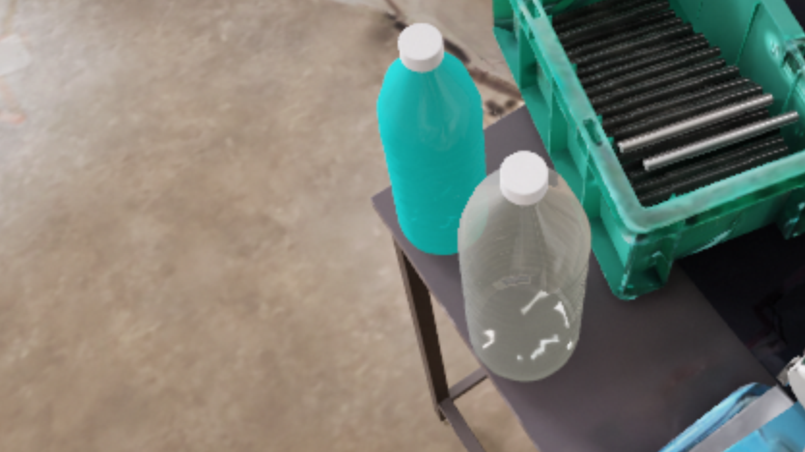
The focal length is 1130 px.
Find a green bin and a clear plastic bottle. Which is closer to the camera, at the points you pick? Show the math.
Green bin: pixel (738, 4), depth: about 100.0 cm
Clear plastic bottle: pixel (499, 269), depth: about 74.8 cm
Compare the depths: 74.8 < 100.0
Closer to the camera: clear plastic bottle
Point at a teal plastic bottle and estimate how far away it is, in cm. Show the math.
Location: (439, 122)
Opposite edges: (386, 161), (484, 149)
Apparent size = sqrt((484 - 386)^2 + (161 - 149)^2) = 99 px
Real size: about 7.7 cm
Distance = focal length * real size / apparent size = 1130 * 7.7 / 99 = 87.9 cm
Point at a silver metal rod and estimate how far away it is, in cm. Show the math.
Location: (641, 140)
Opposite edges: (619, 148), (772, 97)
Apparent size = sqrt((772 - 619)^2 + (148 - 97)^2) = 161 px
Real size: about 13.6 cm
Distance = focal length * real size / apparent size = 1130 * 13.6 / 161 = 95.5 cm
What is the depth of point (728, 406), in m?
0.89
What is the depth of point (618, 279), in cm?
98.0
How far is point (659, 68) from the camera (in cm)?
100.5
